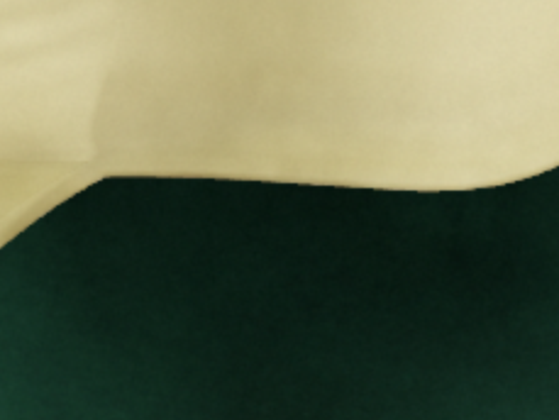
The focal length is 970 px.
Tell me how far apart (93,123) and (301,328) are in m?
0.089

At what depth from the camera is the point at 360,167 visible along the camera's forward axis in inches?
8.15

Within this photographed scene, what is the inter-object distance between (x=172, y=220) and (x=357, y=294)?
0.173ft

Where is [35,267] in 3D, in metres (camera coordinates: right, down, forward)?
(-0.063, 0.015, 0.263)

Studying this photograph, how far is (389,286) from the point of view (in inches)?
10.13

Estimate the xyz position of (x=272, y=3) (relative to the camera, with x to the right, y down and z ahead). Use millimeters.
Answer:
(-1, -42, 197)

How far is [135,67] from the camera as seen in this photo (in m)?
0.204

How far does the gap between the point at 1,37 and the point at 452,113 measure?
95 millimetres

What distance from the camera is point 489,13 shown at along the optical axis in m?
0.194

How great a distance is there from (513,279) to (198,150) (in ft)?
0.312

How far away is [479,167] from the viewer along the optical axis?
0.204 metres

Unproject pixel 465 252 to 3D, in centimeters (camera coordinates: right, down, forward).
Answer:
(4.8, 1.1, 24.9)

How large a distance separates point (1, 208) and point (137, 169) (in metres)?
0.028

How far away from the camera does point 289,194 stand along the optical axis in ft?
0.797

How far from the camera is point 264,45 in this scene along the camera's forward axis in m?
0.202

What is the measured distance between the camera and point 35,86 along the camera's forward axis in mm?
209

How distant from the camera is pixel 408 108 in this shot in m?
0.207
